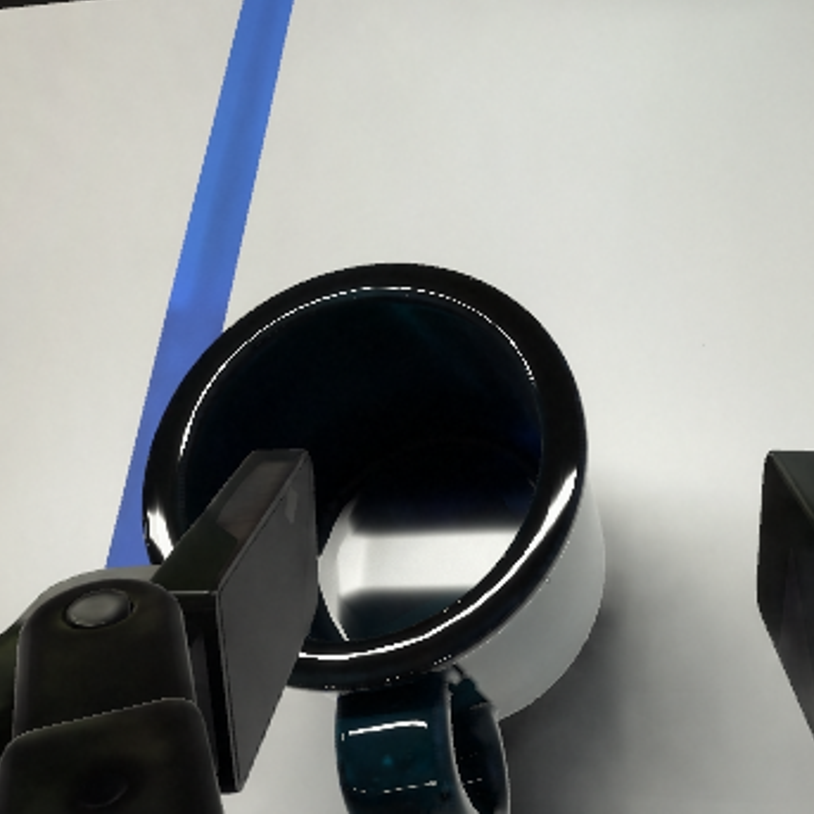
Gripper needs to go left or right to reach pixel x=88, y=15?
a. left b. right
a
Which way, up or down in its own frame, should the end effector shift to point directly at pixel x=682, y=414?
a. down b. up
a
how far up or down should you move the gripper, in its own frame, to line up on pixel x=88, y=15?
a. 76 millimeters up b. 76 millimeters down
a
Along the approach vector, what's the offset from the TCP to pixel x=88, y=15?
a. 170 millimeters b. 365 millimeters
b
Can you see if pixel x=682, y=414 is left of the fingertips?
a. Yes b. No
b
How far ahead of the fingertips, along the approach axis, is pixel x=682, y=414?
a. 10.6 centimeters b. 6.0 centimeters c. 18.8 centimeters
c
